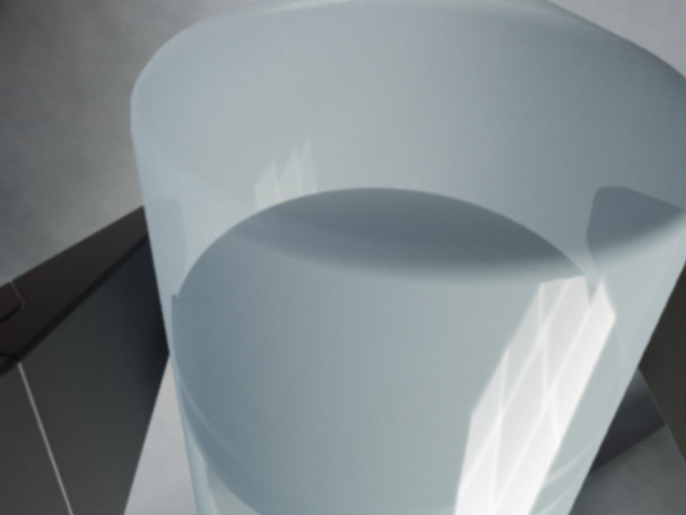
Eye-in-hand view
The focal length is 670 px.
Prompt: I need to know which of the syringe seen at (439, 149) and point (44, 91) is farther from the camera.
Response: point (44, 91)

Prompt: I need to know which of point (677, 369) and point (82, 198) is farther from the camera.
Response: point (82, 198)

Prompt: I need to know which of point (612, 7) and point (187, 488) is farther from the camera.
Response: point (187, 488)

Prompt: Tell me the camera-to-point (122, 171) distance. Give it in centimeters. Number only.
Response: 21.8

